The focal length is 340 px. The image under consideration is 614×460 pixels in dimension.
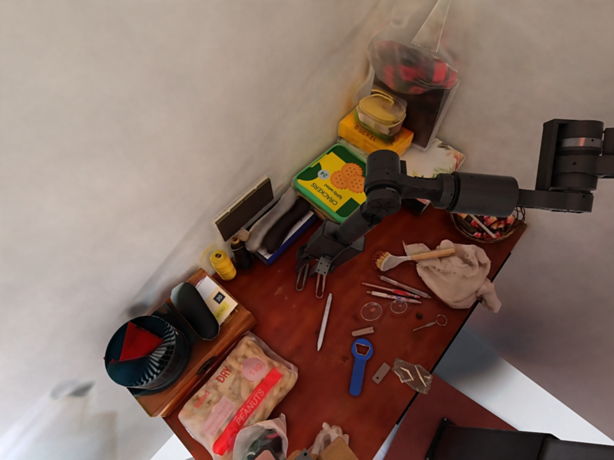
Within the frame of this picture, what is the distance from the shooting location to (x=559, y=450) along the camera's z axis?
76.8 cm

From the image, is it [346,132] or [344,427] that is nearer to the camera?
[344,427]

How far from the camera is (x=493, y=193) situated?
54.2cm

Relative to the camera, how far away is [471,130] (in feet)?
2.93

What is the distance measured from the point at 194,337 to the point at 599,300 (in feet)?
3.73

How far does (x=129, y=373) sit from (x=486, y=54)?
3.213ft

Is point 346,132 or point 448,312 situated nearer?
point 448,312

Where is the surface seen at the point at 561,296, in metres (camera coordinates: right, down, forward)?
(0.822, 0.214, 1.080)

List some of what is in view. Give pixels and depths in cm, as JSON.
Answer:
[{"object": "glasses case", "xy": [185, 306], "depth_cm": 70.8}, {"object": "flat red wedge", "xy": [134, 346], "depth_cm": 62.9}, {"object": "blue bottle opener", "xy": [358, 357], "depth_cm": 77.2}, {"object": "beige cloth", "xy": [469, 262], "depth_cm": 81.0}]

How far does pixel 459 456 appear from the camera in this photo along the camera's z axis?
3.858 feet

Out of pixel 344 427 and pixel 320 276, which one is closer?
pixel 344 427

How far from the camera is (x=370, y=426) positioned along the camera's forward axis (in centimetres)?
71.3

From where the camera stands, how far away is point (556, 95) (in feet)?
2.30

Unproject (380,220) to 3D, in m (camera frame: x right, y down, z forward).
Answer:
(0.131, -0.017, 0.596)

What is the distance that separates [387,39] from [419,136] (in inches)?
10.45

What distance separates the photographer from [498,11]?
67.0cm

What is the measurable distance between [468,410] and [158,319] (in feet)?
4.82

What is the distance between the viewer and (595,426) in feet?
4.84
